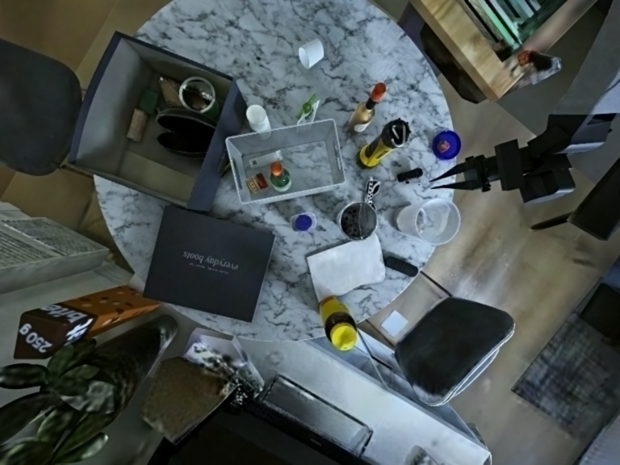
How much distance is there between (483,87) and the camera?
56.9 cm

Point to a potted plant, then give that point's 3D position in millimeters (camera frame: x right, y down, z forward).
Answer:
(76,402), at (-490, 356, 423)

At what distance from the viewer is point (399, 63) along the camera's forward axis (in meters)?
0.59

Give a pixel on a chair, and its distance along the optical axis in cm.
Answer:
[465, 353], 66.1 cm

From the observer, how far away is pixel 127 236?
572 mm

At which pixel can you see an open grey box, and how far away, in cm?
[102,136], 49.0 cm

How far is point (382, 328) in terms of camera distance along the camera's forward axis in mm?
1436

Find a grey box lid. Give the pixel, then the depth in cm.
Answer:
[218, 257], 56.1 cm

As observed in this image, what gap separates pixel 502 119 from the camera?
1.37 metres

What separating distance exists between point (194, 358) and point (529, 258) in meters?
2.15

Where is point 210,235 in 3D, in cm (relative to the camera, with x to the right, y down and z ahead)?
(-27.4, 0.8, 55.5)

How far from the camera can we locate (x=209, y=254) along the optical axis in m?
0.56

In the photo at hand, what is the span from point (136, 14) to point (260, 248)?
1.67 m

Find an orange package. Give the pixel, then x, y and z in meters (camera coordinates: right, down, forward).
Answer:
[44,326], at (-0.569, 0.202, 0.433)

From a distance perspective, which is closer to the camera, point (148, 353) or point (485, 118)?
point (148, 353)

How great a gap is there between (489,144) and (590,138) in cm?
134.3

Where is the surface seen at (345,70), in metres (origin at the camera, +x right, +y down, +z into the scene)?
(0.103, -0.465, 0.580)

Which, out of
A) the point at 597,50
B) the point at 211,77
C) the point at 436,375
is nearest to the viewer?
the point at 597,50

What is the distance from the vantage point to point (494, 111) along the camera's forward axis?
4.458 feet

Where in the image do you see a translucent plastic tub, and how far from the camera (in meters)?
(425,224), 0.598 meters

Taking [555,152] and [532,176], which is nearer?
[555,152]

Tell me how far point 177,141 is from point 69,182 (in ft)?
4.15

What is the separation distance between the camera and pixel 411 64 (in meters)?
0.59
